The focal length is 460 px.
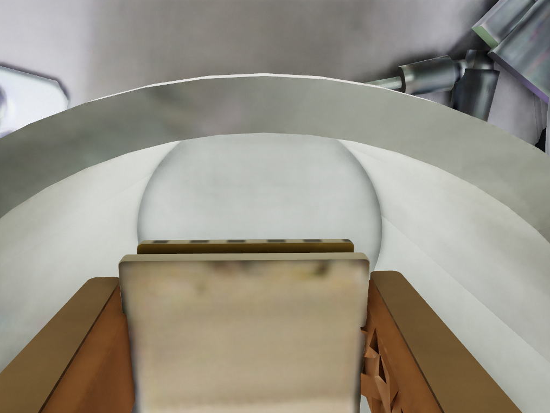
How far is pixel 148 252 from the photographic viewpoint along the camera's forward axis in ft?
0.202

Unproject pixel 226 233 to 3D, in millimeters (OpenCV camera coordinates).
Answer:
(-12, 7, 113)

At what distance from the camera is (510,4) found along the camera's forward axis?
10.9 cm

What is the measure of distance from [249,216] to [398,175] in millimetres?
45

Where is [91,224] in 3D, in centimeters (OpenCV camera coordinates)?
(-3.2, 0.3, 8.0)

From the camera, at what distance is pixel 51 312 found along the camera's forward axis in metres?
0.073

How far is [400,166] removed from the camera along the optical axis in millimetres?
66

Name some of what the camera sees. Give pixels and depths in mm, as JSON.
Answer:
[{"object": "small metal cylinder", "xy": [432, 77], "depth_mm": 118}]

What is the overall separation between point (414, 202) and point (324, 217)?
33 mm

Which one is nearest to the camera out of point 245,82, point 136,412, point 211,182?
point 245,82

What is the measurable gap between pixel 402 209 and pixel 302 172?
0.026m

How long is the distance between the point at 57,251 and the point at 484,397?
59 mm

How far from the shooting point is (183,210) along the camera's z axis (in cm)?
11.1

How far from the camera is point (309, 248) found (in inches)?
2.46

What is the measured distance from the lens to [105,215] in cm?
8.6

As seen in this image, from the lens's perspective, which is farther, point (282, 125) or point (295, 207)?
point (295, 207)

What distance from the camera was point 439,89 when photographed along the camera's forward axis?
0.121m
